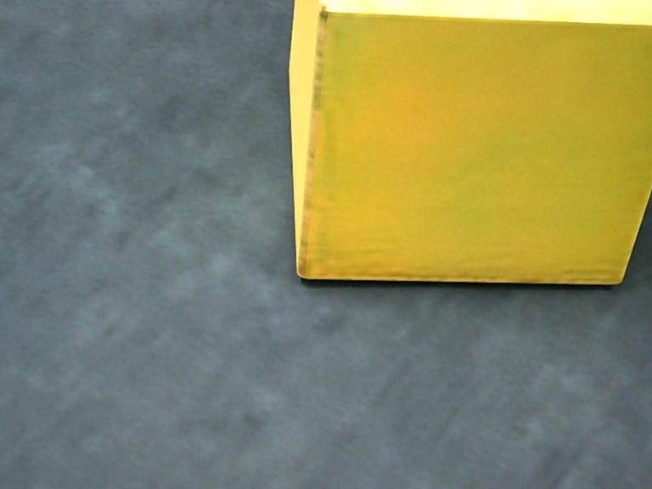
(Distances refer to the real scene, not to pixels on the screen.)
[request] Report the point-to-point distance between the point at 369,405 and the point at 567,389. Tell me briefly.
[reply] Roughly 4.1 cm in a straight line.
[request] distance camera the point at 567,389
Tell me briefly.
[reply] Approximately 30.8 cm.
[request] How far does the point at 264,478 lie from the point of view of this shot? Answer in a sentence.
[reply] I'd say 28.6 cm.
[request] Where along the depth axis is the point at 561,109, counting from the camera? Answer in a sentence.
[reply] It's 29.0 cm away.
